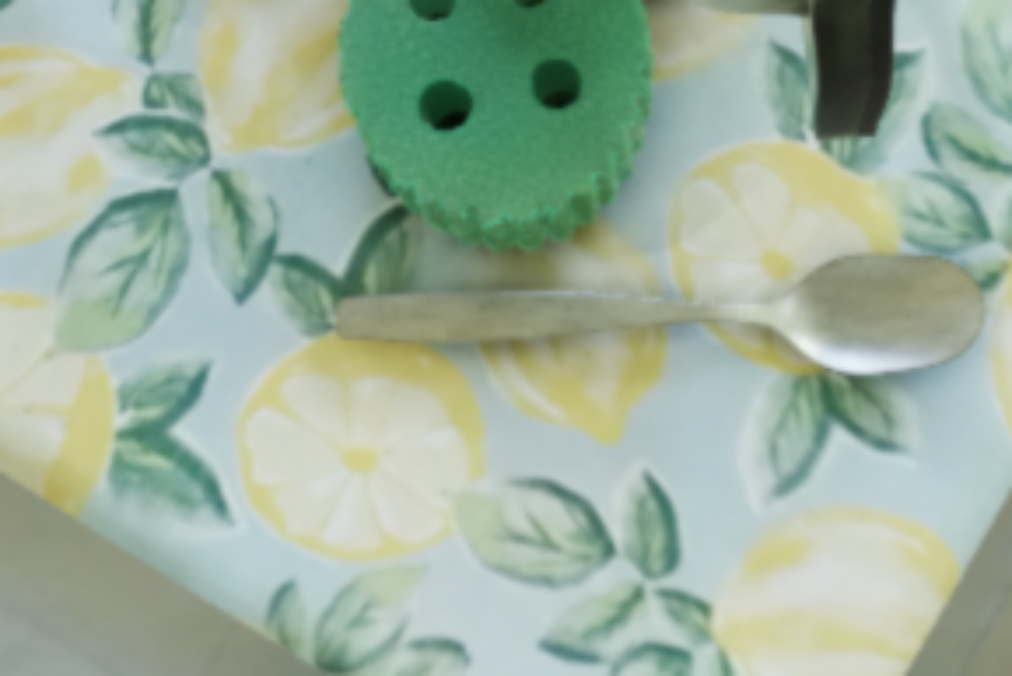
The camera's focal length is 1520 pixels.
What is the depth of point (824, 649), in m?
0.480
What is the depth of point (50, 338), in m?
0.487
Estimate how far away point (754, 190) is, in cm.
49.8
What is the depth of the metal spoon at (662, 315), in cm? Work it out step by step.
Physical size ≈ 20.5 cm
Opposite edges: (337, 315), (983, 315)
Size in the image = 983 − 337 = 646 px
Distance = focal length × physical size / size in the image = 1520 × 20.5 / 646 = 48.2 cm
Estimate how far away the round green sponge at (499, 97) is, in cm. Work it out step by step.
Physical size ≈ 9.6 cm
Opposite edges: (339, 54), (644, 137)
Size in the image = √((644 − 339)² + (137 − 54)²) = 316 px
Distance = focal length × physical size / size in the image = 1520 × 9.6 / 316 = 46.2 cm
